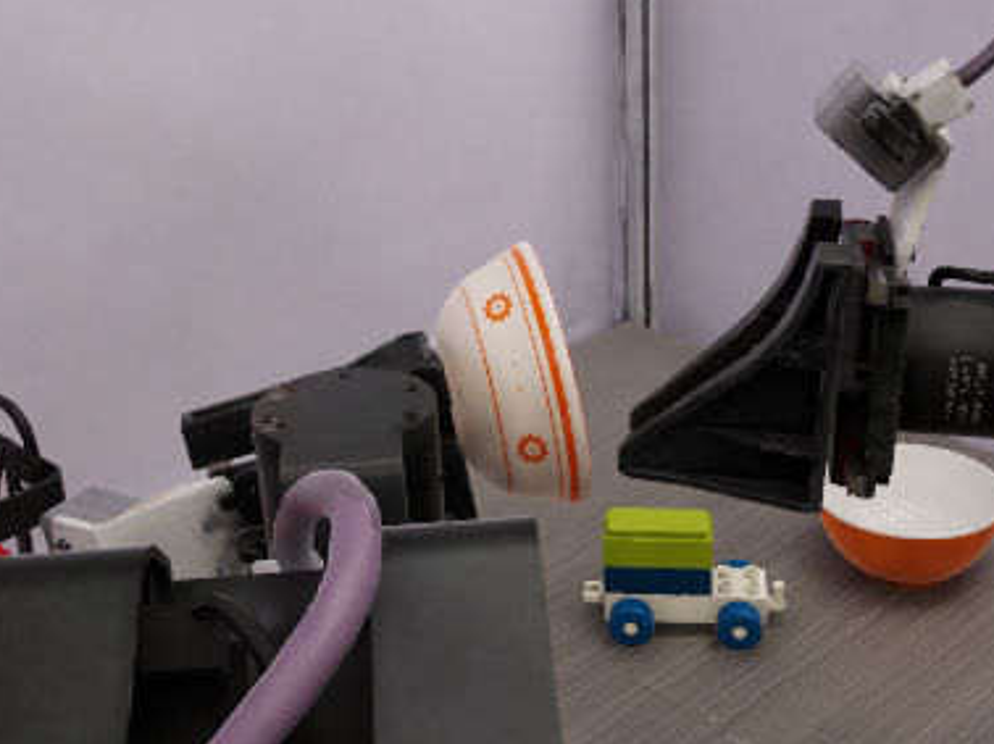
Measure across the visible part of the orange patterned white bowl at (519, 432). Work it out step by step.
Real size ≈ 10.0 cm
Edge pixels: (476, 271), (543, 499)
Size in the image = sqrt((543 - 476)^2 + (499 - 271)^2) = 238 px
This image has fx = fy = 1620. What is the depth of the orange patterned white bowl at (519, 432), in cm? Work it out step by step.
Depth = focal length * real size / size in the image = 1620 * 10.0 / 238 = 68.1 cm
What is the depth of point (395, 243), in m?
1.264
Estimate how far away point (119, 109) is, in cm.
107.1
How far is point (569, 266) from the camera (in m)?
1.404
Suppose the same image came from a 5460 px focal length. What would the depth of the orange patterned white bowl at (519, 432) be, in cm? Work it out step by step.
Depth = focal length * real size / size in the image = 5460 * 10.0 / 238 = 229.4 cm
